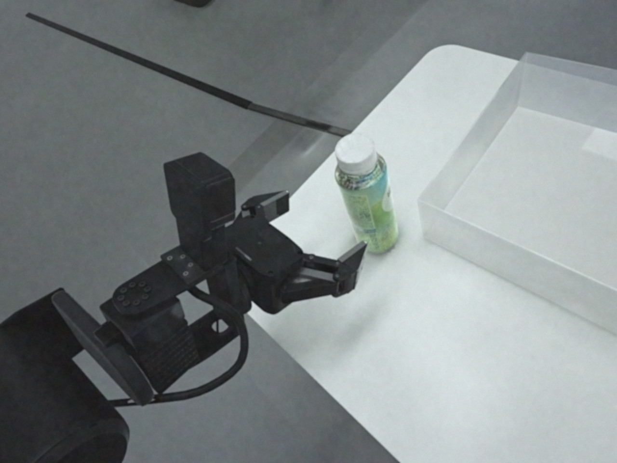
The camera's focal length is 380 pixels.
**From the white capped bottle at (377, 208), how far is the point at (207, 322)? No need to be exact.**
8 inches

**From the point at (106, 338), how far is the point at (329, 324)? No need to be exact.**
11 inches

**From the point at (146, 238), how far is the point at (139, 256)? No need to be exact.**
3 inches

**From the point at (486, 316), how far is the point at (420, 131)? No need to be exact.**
12 inches

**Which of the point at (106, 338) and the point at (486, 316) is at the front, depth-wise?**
the point at (106, 338)

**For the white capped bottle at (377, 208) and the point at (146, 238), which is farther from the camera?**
the point at (146, 238)

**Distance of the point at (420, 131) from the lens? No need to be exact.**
23 inches

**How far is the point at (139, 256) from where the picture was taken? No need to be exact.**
67 inches

